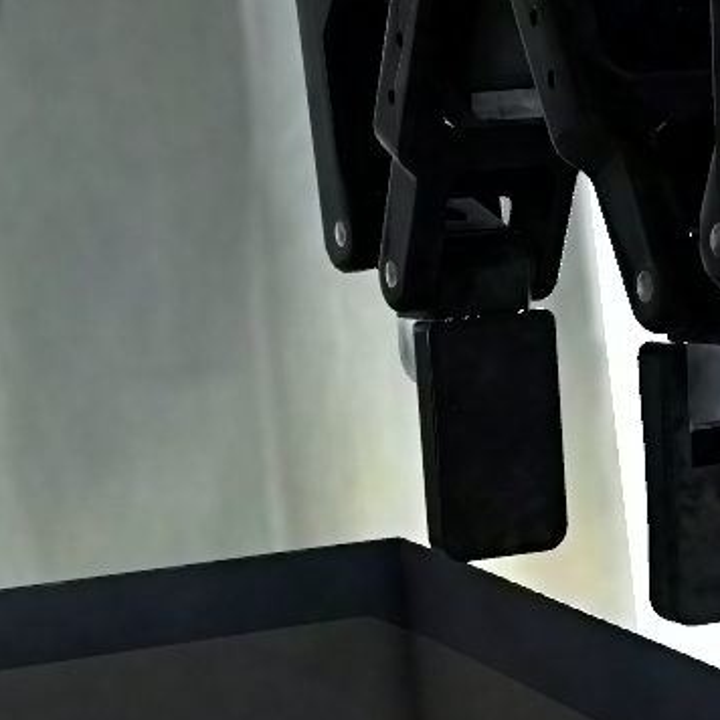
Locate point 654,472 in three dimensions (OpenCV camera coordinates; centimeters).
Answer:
(3.8, 1.5, 33.2)

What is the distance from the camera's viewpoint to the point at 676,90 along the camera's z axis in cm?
33.2

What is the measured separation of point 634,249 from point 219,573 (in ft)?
1.123

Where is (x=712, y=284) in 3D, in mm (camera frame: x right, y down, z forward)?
(44, -9, 320)

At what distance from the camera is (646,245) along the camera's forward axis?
32.4 cm

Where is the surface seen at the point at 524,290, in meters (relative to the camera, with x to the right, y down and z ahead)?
(0.026, -0.011, 0.398)

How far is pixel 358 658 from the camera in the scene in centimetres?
66.6

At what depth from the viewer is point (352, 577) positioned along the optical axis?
664 millimetres

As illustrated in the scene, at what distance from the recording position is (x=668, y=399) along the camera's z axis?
328 mm

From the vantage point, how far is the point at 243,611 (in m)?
0.657

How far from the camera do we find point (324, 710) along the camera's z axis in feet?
2.179

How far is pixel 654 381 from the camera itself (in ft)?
1.081

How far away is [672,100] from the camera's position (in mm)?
331
